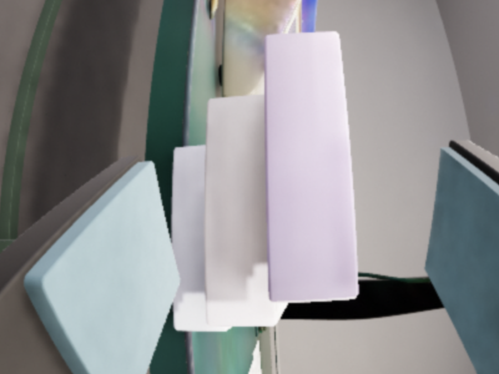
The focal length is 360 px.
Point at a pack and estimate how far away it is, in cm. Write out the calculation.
Pixel: (298, 64)
Edge pixels: (265, 168), (351, 165)
Apparent size = √((351 - 265)² + (168 - 165)²) = 86 px
Actual size ≈ 3.0 cm
Distance from the camera = focal length · actual size / apparent size = 360 · 3.0 / 86 = 12.6 cm
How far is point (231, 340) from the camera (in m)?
0.329
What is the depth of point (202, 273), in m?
0.187
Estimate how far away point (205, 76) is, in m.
0.281
